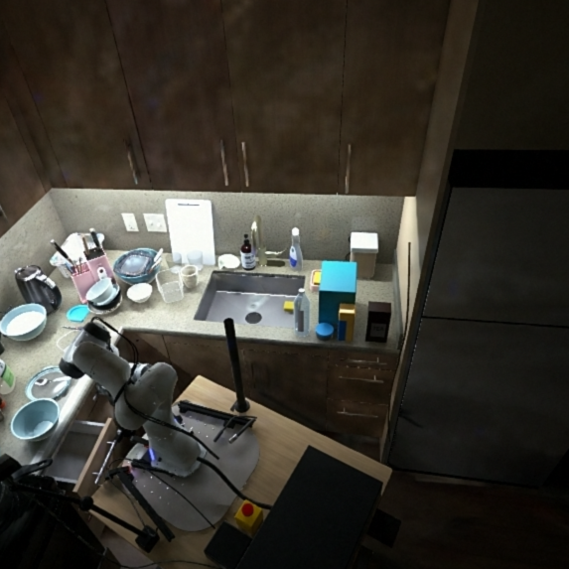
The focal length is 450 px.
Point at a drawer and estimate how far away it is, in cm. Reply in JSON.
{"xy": [368, 422], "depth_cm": 241.7}
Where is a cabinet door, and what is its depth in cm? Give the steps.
Pixel: (390, 102)
Edges: (343, 81), (434, 86)
Size in the image = sqrt((434 - 343)**2 + (86 - 81)**2) = 91 px
Physical size ~ 30.9 cm
Distance = focal length * physical size / size in the image = 450 * 30.9 / 91 = 152.8 cm
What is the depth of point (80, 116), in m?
1.860
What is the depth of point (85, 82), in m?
1.761
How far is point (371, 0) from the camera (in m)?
1.416
